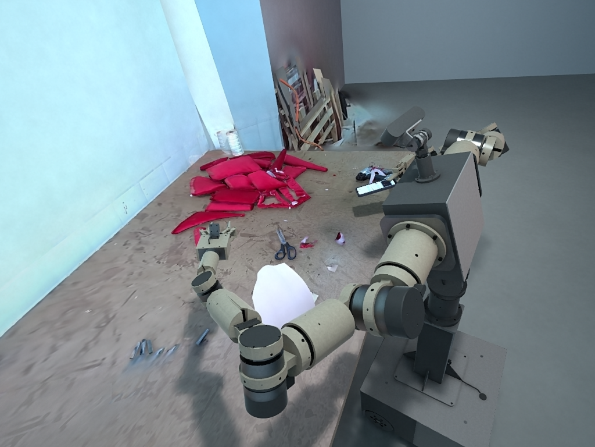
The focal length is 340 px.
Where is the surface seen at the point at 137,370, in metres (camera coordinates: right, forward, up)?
(-0.511, 1.075, -0.468)

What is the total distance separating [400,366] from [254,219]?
957 millimetres

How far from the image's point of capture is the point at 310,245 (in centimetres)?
141.6

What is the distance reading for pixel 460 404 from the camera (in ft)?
4.55

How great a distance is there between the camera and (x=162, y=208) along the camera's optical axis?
1.83 m

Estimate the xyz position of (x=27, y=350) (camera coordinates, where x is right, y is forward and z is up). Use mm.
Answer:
(-964, 1200, -452)

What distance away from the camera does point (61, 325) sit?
1.27 m

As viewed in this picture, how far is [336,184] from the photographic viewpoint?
1.76 metres

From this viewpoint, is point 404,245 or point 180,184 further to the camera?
point 180,184

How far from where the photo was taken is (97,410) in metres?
0.99

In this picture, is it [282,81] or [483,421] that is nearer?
[483,421]

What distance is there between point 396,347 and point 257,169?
3.754 ft

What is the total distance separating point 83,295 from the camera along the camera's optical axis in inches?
54.28

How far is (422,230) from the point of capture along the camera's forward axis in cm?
86.1

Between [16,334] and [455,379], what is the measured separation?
5.803ft

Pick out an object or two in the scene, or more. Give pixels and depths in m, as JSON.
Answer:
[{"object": "red fabric scrap", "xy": [264, 185], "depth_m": 1.740}, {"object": "red fabric offcut", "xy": [303, 199], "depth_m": 1.688}, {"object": "smartphone", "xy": [379, 188], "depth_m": 1.392}]

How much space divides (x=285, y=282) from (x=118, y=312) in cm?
71.1
